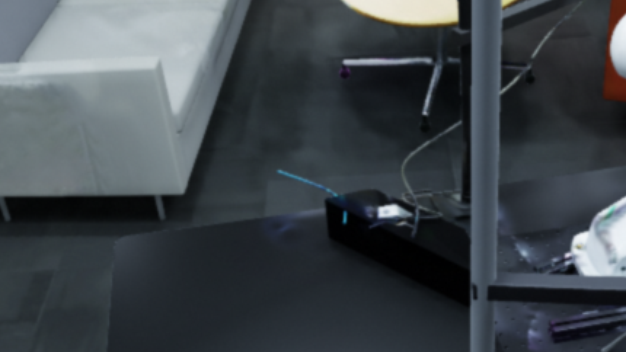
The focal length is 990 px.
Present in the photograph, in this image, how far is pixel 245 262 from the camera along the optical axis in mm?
1618

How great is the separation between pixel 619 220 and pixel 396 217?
332 millimetres

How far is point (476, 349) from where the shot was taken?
1.109 m

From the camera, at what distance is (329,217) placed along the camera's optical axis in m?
1.614

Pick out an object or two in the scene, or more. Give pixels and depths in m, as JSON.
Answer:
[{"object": "sofa", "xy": [125, 89], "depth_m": 2.721}]

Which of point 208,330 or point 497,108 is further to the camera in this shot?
point 208,330

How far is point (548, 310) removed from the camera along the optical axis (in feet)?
4.745

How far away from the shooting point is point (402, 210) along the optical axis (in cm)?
155.0

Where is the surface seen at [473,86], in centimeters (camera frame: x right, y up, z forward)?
(14.9, 8.3, 91.9)

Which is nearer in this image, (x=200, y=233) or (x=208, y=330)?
(x=208, y=330)

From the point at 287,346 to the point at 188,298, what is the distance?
199 mm

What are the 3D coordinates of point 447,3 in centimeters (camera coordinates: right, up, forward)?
(39.5, 50.6, 291.4)

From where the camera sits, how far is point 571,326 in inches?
54.28

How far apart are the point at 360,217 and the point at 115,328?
416 mm

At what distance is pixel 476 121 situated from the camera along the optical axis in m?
0.937

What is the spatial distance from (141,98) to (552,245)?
1480 millimetres

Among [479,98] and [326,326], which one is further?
[326,326]

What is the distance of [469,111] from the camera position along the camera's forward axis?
1.567m
